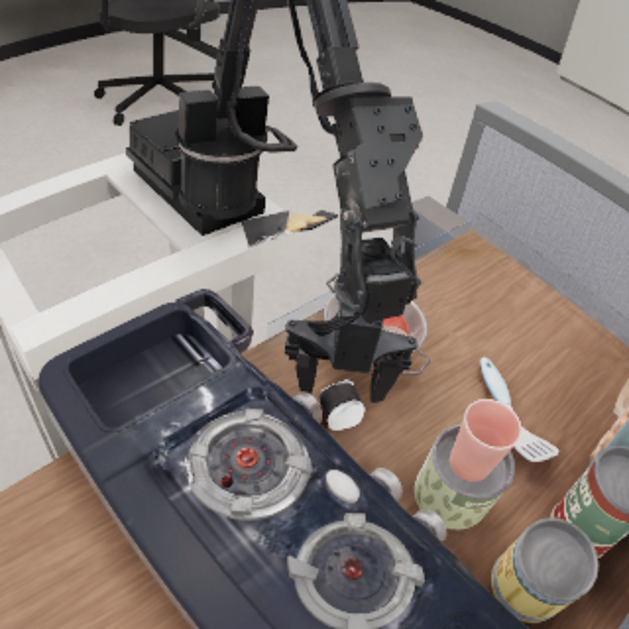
The dark blue stove @ x=339, y=569 is how far from the pink cup @ x=492, y=441? A rough figure will do. 15 centimetres.
Which lies at a shorter distance from the camera: the pink cup @ x=492, y=441 or the dark blue stove @ x=339, y=569? The dark blue stove.
What is the distance between the camera and the tomato sauce can @ x=608, y=519? A rough figure will do. 36 centimetres.
In this picture, how far from the camera is pixel x=276, y=626? A rough figure will do. 31 centimetres.
Which lies at the greater depth: pixel x=321, y=484 or pixel x=490, y=604? Pixel x=321, y=484.
Distance of pixel x=268, y=561 from the lens? A rough figure will do. 34 centimetres.
